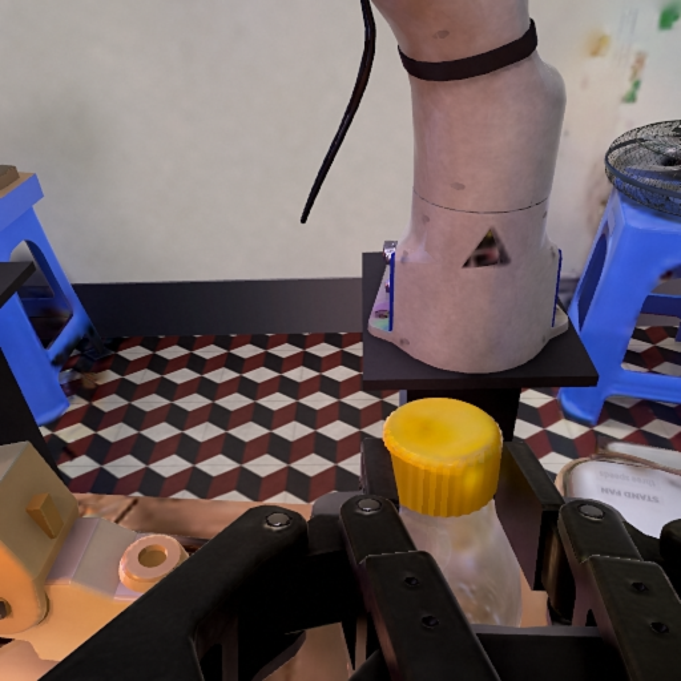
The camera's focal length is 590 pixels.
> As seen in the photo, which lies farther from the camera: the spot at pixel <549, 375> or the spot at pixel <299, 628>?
The spot at pixel <549, 375>.
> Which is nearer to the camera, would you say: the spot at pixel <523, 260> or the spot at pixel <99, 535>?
The spot at pixel <99, 535>.
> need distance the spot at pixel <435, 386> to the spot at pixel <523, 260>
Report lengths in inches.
5.0 in.
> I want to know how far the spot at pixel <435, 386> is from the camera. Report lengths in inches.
20.0 in.
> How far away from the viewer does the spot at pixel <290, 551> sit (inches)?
4.3 in.
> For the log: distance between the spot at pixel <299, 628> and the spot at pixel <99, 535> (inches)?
4.6 in.
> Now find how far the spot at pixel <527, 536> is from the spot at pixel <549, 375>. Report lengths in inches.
15.2 in.
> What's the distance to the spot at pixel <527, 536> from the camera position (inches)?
5.4 in.
